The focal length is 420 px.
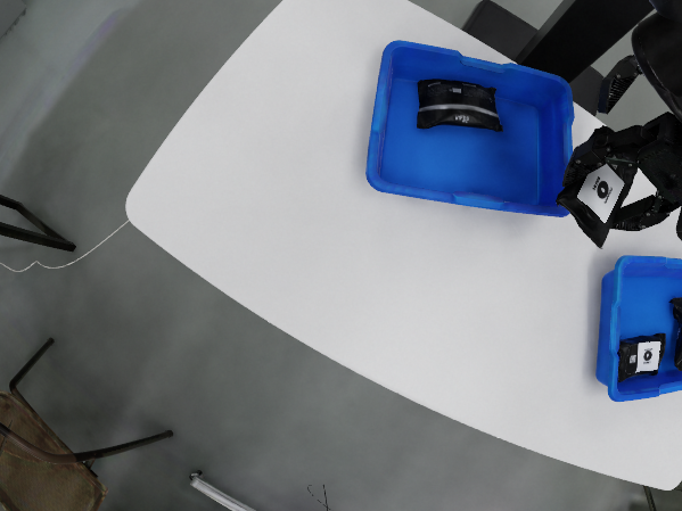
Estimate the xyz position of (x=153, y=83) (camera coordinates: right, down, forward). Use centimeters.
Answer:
(-74.0, -61.1, 138.2)

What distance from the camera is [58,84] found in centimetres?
136.0

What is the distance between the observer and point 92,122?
1.357m

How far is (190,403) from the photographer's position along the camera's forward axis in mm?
1300

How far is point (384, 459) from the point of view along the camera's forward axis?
1315mm

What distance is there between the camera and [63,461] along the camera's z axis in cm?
75.1

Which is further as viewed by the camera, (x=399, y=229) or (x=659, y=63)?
(x=399, y=229)

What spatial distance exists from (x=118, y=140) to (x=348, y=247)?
119.7 cm

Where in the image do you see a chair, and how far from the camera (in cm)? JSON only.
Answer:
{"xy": [32, 460], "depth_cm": 85.6}

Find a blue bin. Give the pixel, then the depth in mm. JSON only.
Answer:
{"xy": [506, 169], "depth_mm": 622}

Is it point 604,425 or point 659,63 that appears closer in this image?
point 659,63

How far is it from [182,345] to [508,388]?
106.9 centimetres

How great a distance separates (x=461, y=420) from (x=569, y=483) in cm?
122.9

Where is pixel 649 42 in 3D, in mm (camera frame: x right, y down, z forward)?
(236, -158, 225)

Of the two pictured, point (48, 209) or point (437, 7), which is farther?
point (437, 7)

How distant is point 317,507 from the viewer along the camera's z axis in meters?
1.288

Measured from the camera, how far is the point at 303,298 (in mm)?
593

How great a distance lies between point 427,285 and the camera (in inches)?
23.73

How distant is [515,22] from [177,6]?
4.429 ft
